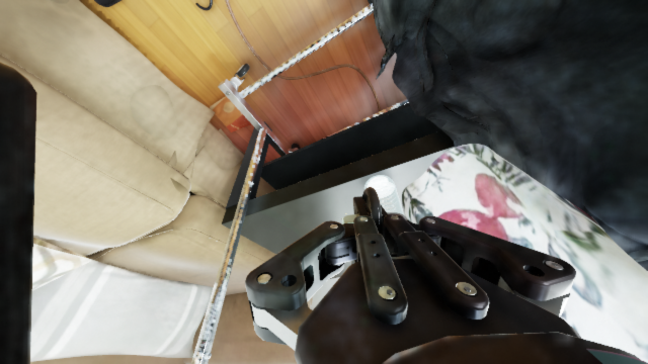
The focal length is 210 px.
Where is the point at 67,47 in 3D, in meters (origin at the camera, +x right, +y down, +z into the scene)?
(-0.562, -0.296, 0.461)

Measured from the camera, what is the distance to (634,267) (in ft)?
0.543

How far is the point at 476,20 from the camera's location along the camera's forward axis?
1.230 ft

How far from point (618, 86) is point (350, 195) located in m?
0.367

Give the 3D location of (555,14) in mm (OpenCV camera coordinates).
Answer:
(299, -217, 273)

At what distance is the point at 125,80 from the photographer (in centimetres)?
55.8

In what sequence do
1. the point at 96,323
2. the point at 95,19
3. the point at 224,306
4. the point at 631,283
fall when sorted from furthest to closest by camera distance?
1. the point at 224,306
2. the point at 96,323
3. the point at 95,19
4. the point at 631,283

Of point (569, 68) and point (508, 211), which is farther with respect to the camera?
point (569, 68)

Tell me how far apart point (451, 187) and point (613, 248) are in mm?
137

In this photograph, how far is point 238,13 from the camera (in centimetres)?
58.0

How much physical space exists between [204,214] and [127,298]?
50.6cm

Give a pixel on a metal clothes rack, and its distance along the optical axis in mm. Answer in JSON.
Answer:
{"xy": [209, 336], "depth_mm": 343}

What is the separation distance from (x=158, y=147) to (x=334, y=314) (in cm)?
71.1

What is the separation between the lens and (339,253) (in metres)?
0.116

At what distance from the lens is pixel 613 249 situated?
0.179 metres

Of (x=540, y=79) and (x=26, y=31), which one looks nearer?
(x=540, y=79)

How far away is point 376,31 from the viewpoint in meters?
0.618

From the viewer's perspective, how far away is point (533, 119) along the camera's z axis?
0.923 feet
